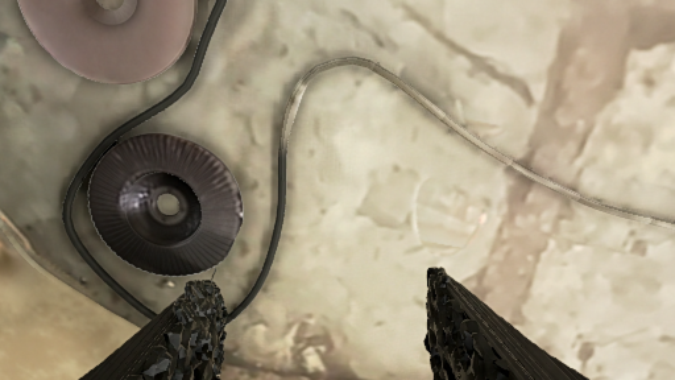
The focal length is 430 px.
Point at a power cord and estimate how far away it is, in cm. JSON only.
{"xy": [496, 153], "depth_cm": 29.4}
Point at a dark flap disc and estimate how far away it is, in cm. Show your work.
Position in the image: (143, 162)
Edges: (95, 169), (234, 239)
Apparent size = √((234 - 95)² + (239 - 169)²) = 156 px
Real size ≈ 10.3 cm
Depth = focal length × real size / apparent size = 430 × 10.3 / 156 = 28.4 cm
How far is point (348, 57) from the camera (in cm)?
27.4
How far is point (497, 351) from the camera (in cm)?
6.3
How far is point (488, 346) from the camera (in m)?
0.065
